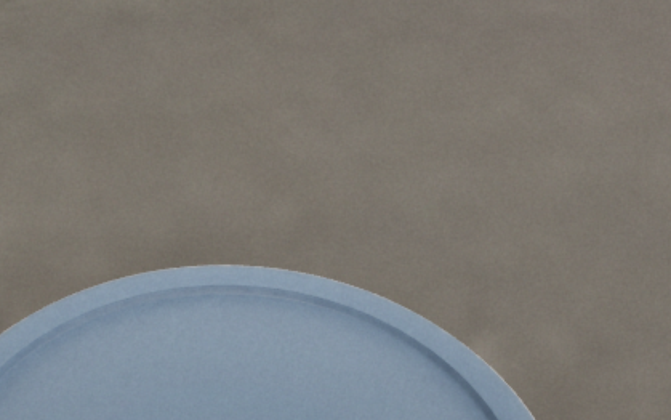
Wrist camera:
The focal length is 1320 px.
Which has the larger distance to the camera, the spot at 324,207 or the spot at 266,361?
spot at 324,207
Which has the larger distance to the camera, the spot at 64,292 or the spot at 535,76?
spot at 535,76
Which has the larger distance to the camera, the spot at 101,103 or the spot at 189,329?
spot at 101,103
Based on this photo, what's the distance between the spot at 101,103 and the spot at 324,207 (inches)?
3.1
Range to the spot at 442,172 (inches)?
15.0
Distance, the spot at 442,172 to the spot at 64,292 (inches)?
4.5
